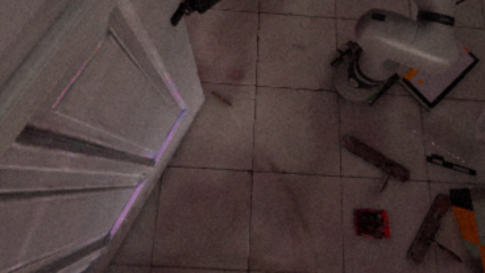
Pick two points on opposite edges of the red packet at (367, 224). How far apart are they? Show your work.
True span ~ 11.6 cm
Endpoints: (353, 224), (388, 224)
Apparent span = 388 - 353 = 35 px
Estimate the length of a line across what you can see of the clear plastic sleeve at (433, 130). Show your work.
True span ~ 28.6 cm
Endpoints: (403, 112), (475, 157)
Apparent span = sqrt((475 - 403)**2 + (157 - 112)**2) = 85 px
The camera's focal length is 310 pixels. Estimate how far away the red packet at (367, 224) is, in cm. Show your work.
Depth = focal length * true span / apparent span = 310 * 11.6 / 35 = 102.7 cm
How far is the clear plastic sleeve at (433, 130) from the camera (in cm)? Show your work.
Depth = focal length * true span / apparent span = 310 * 28.6 / 85 = 104.3 cm
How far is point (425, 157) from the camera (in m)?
1.078
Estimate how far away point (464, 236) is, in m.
0.998
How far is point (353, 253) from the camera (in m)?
0.984
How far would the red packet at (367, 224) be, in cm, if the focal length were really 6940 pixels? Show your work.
Depth = focal length * true span / apparent span = 6940 * 11.6 / 35 = 2300.1 cm
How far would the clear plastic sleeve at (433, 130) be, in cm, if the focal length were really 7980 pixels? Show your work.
Depth = focal length * true span / apparent span = 7980 * 28.6 / 85 = 2685.0 cm
